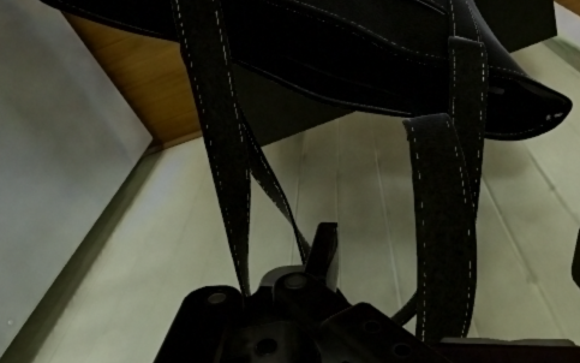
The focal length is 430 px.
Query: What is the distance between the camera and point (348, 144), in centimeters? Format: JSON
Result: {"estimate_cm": 90.7}
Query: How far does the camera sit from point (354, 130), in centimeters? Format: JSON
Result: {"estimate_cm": 94.5}
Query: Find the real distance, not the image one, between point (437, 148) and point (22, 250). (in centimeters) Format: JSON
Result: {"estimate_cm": 80.2}
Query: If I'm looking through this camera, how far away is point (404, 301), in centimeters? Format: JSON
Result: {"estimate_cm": 53.5}
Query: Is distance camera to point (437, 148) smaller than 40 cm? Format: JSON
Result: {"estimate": true}
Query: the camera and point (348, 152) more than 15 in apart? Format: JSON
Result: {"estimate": true}
